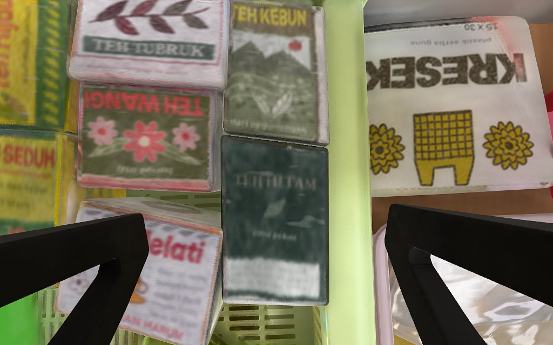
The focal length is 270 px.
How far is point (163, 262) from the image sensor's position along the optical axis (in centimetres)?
12.2

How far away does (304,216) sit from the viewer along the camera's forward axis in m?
0.12

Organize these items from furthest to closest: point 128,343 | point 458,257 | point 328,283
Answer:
point 128,343 → point 328,283 → point 458,257

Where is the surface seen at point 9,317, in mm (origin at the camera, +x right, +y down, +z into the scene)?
(-157, 85, 159)

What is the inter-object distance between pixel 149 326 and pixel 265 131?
103mm

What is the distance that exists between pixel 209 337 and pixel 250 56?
135 mm

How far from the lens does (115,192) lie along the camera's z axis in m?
0.17

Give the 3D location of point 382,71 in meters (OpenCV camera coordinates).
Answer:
(0.074, -0.071, 0.188)

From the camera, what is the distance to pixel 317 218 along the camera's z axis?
4.92 inches

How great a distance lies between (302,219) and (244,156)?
0.04 m

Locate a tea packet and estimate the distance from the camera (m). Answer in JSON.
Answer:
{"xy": [272, 240], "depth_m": 0.124}

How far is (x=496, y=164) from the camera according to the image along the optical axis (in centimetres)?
18.7

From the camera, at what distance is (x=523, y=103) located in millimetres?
186

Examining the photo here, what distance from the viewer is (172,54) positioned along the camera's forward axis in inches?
5.04

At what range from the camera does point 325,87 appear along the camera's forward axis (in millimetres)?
131

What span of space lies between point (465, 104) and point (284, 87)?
0.14 m

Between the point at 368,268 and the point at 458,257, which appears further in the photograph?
the point at 368,268

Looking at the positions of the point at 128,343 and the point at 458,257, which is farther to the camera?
the point at 128,343
